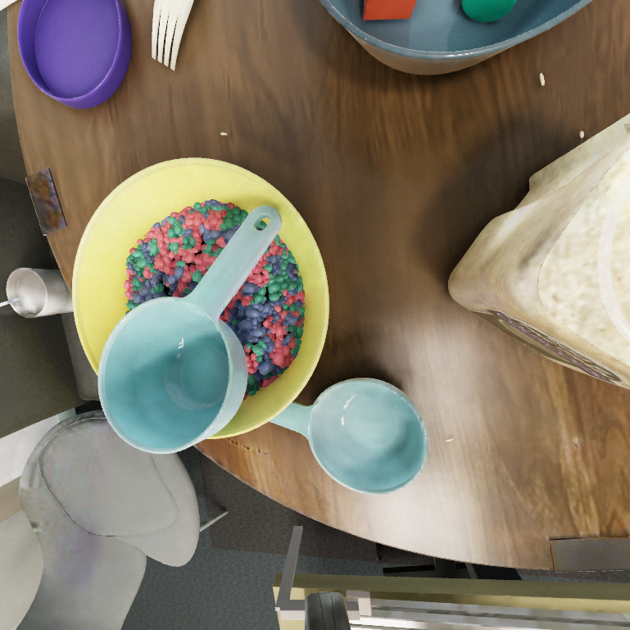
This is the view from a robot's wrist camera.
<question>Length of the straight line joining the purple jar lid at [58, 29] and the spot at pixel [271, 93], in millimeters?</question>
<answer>About 187 mm.</answer>
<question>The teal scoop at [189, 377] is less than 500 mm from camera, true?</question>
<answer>Yep.</answer>
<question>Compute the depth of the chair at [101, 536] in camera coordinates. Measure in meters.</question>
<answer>About 1.007 m.</answer>
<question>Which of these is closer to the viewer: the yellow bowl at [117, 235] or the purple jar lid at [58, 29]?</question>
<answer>The yellow bowl.</answer>
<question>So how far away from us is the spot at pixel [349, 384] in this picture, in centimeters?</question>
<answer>About 24.7 cm.</answer>
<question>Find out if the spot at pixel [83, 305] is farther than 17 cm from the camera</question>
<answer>Yep.</answer>
